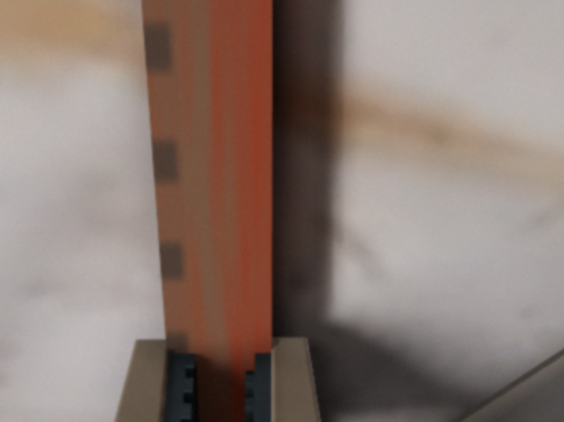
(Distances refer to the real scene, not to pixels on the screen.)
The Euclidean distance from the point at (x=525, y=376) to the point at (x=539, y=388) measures 0.002 m.
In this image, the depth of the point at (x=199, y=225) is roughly 0.122 m.
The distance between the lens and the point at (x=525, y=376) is 0.146 m.
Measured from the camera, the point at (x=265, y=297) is 0.128 m away.
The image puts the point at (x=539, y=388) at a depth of 0.145 m.
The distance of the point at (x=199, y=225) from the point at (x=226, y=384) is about 0.024 m.
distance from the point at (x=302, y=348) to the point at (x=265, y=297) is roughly 0.009 m
